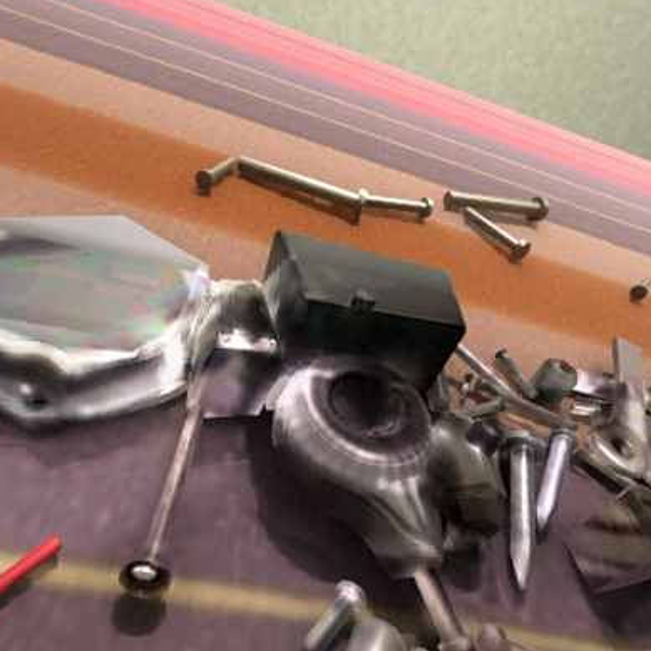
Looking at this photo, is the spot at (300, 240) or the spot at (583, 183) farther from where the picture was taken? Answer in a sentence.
Measured from the camera, the farther of the spot at (300, 240) and the spot at (583, 183) is the spot at (583, 183).
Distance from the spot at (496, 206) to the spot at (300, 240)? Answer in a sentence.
In the real scene, the spot at (300, 240) and the spot at (496, 206) are separated by 5.4 in, point to point.
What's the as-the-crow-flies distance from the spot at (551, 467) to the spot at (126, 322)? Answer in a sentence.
The segment joining the spot at (551, 467) and the spot at (126, 322) has a length of 2.9 in.
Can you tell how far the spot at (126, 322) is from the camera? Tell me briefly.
The depth of the spot at (126, 322) is 2.6 in.
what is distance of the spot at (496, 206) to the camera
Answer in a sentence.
Looking through the camera, the spot at (496, 206) is about 7.4 in away.
